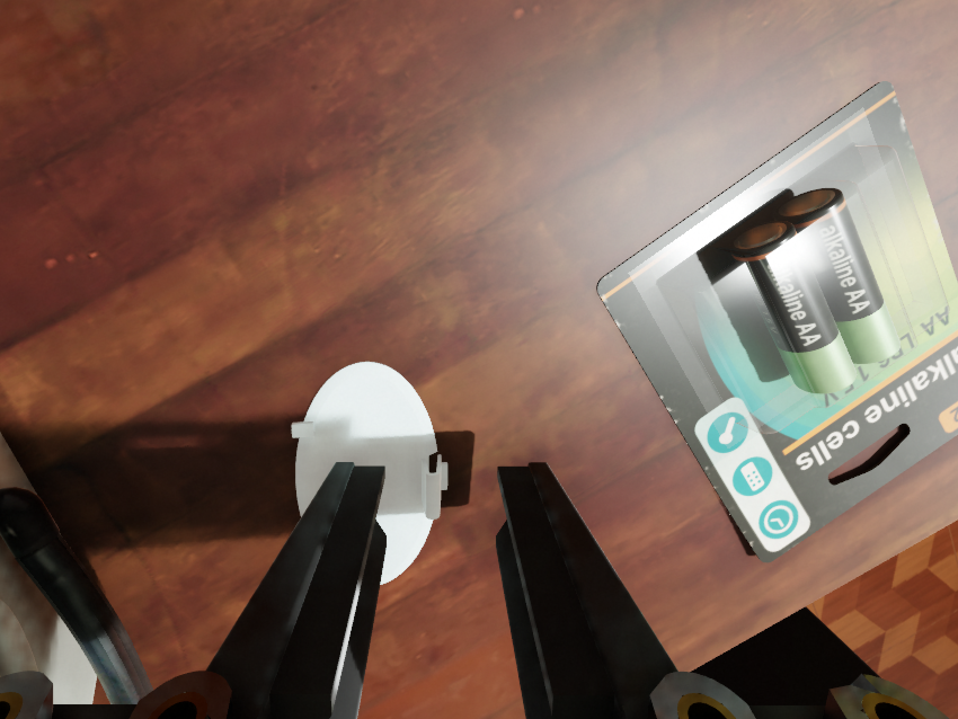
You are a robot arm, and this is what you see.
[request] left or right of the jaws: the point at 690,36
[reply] right
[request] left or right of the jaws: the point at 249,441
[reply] left
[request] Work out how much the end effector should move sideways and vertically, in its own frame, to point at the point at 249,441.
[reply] left 5.0 cm, then up 1.3 cm
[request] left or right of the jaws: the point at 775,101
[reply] right
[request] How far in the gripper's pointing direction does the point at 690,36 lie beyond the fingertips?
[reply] 1.8 cm
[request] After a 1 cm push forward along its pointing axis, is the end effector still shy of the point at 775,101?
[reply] yes
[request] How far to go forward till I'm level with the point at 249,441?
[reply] 1.0 cm
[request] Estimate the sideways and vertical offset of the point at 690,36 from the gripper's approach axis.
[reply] right 6.0 cm, then up 11.3 cm
